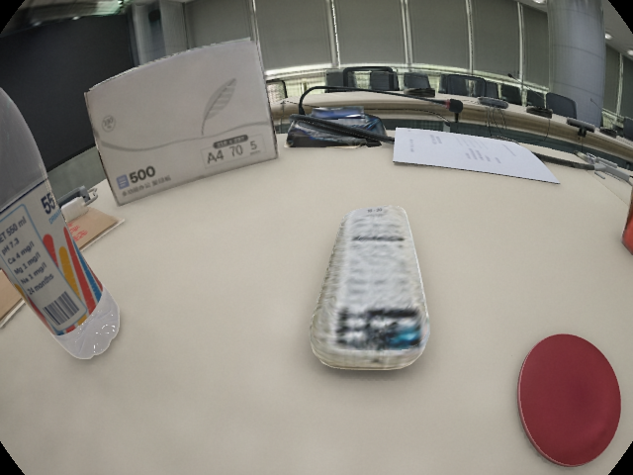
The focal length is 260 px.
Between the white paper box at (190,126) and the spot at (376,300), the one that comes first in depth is the spot at (376,300).
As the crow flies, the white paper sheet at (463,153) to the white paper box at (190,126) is 45.5cm.
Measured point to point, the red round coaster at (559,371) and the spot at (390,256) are 13.9cm apart.
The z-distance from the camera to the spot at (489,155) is 36.3cm.
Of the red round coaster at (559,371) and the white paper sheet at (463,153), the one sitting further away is the white paper sheet.
